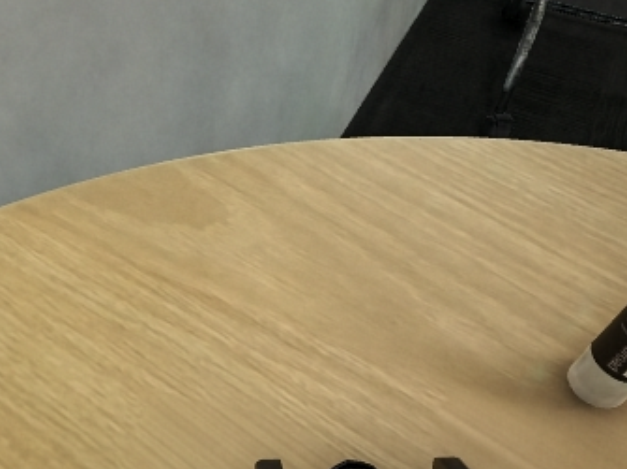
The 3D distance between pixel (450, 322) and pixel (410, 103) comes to 123.4 cm.
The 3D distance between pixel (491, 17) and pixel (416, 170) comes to 150.5 cm.
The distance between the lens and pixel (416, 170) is 27.1 cm.
